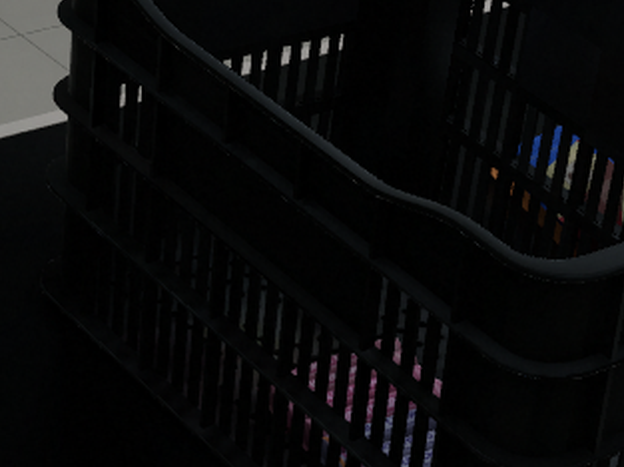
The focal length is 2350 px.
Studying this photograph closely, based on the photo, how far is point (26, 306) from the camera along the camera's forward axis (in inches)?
73.53

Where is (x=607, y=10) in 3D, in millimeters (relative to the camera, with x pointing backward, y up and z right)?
(-1787, 170, 225)

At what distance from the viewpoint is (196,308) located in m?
1.691

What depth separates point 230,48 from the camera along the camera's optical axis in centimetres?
189.4

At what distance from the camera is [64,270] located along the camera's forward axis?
1867 mm

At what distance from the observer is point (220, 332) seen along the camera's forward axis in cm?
166.7

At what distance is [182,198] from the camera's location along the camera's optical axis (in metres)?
1.677

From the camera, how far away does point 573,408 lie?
4.717 ft

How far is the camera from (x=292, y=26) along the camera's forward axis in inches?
75.71

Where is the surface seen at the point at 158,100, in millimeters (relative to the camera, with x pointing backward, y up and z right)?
(-1664, 93, -108)

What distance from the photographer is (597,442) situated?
145.4cm

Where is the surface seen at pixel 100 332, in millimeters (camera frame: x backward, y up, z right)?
(-1825, -76, -162)

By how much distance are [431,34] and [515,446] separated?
60.1 cm
